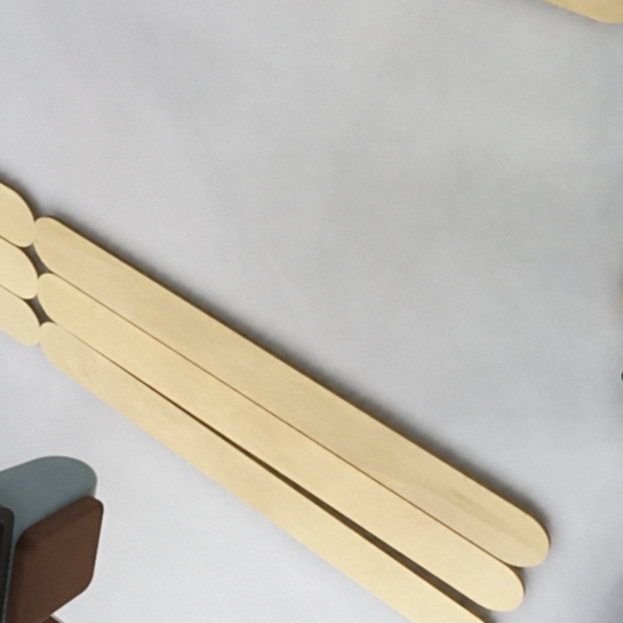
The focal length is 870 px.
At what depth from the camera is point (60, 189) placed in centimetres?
22.2

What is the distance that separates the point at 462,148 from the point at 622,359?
4.9cm

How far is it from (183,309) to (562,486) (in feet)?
0.320

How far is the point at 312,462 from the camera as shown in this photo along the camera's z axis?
21.6 cm

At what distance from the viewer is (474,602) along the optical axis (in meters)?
0.214

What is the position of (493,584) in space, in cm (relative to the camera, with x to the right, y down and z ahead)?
(4.3, 6.4, 20.3)

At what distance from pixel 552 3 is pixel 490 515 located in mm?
110

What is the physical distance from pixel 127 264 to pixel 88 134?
0.107ft

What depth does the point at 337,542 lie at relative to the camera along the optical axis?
0.226 metres

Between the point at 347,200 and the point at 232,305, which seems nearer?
the point at 347,200

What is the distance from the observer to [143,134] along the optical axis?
197 mm

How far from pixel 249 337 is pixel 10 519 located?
86 millimetres

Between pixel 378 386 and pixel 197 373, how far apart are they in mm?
52

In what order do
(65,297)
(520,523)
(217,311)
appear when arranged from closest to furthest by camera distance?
(520,523)
(217,311)
(65,297)

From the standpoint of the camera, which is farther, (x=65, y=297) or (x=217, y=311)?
(x=65, y=297)

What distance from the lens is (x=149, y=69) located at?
0.614 feet

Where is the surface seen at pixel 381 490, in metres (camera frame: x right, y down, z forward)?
(0.017, 0.043, 0.208)

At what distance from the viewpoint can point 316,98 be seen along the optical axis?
16.8cm

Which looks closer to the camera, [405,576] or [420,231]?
[420,231]

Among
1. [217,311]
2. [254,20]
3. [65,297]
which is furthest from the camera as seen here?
[65,297]

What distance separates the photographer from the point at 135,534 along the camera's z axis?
11.26 inches

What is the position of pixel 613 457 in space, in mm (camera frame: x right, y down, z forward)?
(60, 29, 171)

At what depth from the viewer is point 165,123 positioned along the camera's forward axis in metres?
0.192
